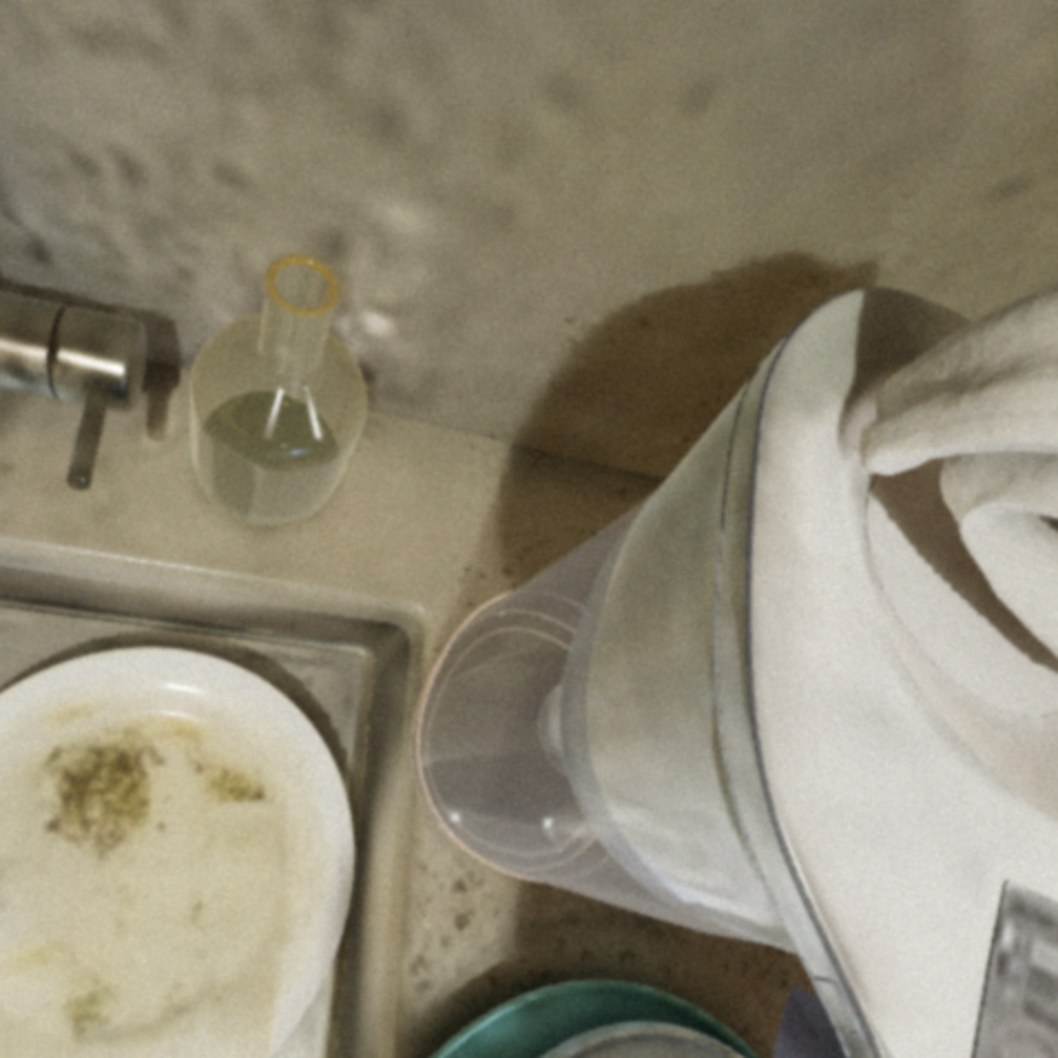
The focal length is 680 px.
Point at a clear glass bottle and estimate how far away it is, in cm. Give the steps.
Pixel: (260, 375)
Endpoints: (190, 388), (365, 388)
Size in the image = 365 - 190 = 175 px
Real size ≈ 7.8 cm
Distance = focal length · real size / size in the image = 680 · 7.8 / 175 = 30.3 cm
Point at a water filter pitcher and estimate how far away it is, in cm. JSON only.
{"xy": [618, 778], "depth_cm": 17.6}
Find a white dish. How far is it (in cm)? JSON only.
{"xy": [149, 877], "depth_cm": 42.9}
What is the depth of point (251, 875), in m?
0.446
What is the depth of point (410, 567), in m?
0.392
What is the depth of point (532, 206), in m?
0.275
